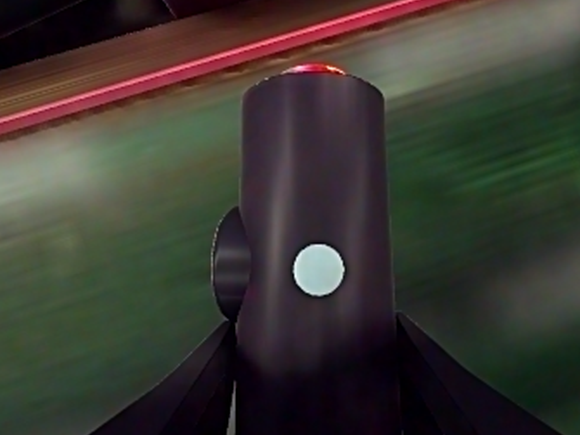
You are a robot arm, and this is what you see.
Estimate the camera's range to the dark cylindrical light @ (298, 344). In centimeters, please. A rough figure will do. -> Depth: 9 centimetres.
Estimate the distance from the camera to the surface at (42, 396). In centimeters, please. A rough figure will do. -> I'd estimate 18 centimetres.
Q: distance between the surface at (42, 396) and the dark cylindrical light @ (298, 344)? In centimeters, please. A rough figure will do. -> I get 15 centimetres.
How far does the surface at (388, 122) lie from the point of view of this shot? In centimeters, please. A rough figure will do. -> Close to 18 centimetres.
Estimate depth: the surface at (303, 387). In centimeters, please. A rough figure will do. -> 8 centimetres from the camera.
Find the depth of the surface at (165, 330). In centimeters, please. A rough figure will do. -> It's 18 centimetres away.
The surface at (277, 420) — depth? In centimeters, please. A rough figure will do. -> 9 centimetres, roughly.
